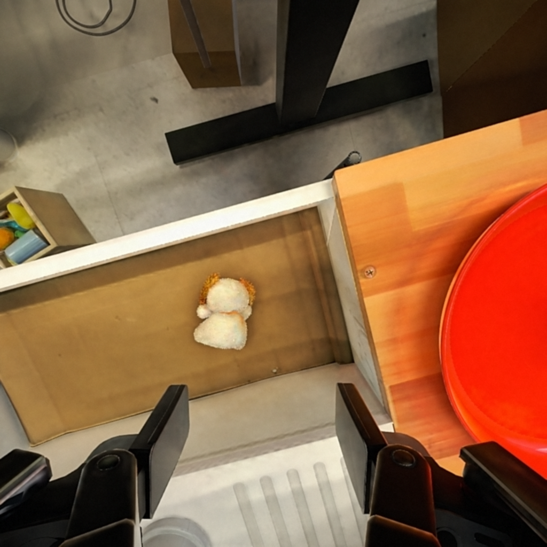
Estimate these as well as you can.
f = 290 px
The small white toy at 224,309 closer than 0.5 m to the lens?

yes

Estimate the distance that separates the spot at 78,261 and the small white toy at 224,309.

Best guess: 0.105 m.

How far does the camera sit from the spot at 502,441?

Depth: 0.180 m.

Let me know the depth of the spot at 173,511.

Around 0.195 m.

